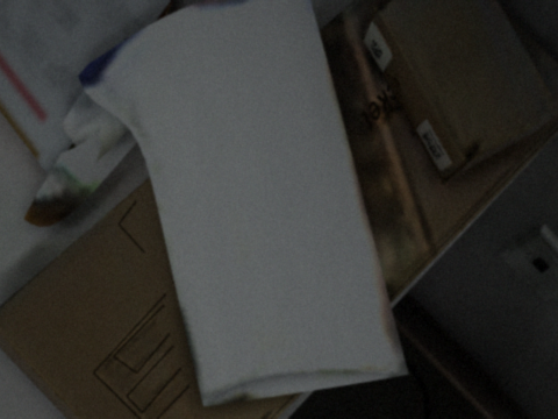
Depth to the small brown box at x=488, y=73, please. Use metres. 0.819 m
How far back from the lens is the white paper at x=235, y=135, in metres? 0.803 m
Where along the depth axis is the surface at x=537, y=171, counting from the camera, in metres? 1.130 m
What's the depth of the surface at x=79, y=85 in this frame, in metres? 0.865 m
